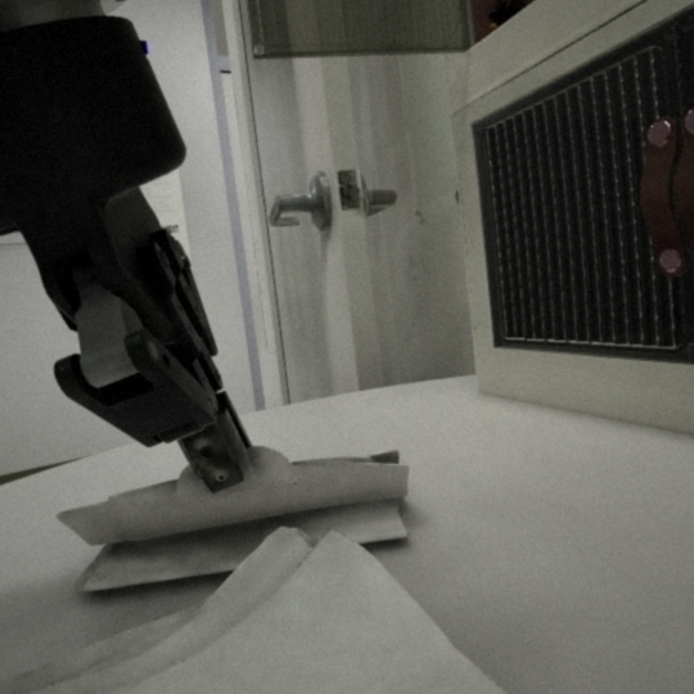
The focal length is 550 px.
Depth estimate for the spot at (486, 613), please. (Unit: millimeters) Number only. 191
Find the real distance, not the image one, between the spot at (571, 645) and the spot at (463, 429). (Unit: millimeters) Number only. 252
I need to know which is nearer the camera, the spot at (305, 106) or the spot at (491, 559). spot at (491, 559)
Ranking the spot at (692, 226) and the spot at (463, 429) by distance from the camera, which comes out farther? spot at (463, 429)
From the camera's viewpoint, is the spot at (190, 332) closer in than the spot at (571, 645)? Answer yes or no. No
